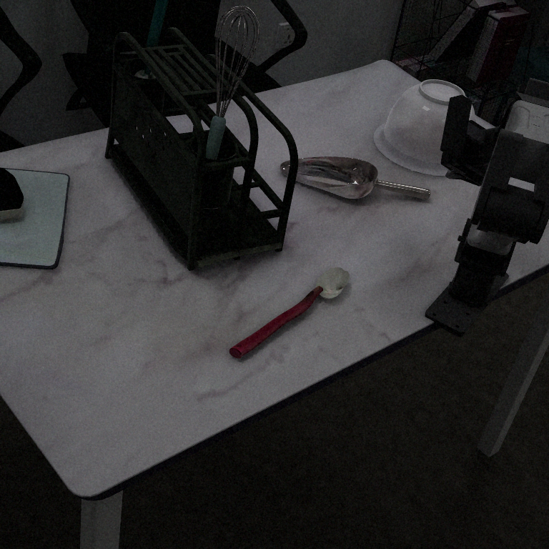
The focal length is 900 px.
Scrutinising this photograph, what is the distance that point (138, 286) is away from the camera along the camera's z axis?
136.2 cm

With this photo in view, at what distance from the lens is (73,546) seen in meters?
1.80

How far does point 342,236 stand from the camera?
60.81 inches

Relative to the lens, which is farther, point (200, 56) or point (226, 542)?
point (226, 542)

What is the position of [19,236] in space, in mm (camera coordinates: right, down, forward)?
(-399, -60, 1404)

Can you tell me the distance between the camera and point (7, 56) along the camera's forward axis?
2.42 metres

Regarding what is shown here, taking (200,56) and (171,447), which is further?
(200,56)

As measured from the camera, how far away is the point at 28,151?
1601mm

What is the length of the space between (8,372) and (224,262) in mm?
400

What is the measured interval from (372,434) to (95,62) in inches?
48.89

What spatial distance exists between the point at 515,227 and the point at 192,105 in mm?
1369

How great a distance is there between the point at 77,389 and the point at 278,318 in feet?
1.03

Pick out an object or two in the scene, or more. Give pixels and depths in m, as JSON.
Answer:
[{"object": "silver metal scoop", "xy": [324, 175], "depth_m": 1.685}, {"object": "utensil", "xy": [335, 277], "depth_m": 1.439}, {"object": "dark green kitchen rack", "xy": [161, 171], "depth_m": 1.435}, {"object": "whisk", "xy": [214, 150], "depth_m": 1.338}]

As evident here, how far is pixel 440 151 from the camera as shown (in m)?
1.74

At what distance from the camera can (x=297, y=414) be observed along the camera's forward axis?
216.7 centimetres

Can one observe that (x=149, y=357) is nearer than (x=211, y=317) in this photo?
Yes

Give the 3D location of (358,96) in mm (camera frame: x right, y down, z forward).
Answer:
(184, -389, 1965)

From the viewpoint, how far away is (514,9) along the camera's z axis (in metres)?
2.88
